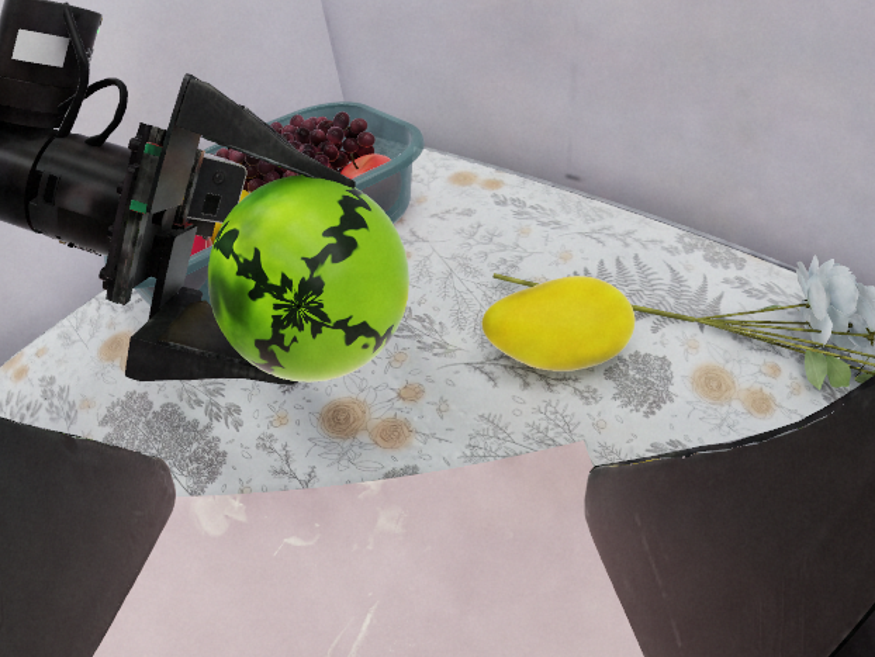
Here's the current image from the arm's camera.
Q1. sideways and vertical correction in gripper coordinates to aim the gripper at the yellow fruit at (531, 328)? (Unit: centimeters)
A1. right 9.3, down 7.6

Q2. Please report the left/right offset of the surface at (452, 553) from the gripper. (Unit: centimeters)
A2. right 3.6

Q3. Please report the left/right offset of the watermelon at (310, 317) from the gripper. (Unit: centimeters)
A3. left 2.6

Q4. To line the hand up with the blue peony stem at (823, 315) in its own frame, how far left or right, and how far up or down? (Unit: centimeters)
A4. right 32.8, down 6.0

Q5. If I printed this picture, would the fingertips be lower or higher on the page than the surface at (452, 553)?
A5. higher

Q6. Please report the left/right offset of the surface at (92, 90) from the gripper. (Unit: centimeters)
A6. left 14.8

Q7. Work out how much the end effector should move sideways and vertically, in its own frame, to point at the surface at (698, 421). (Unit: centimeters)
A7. right 22.0, down 13.6

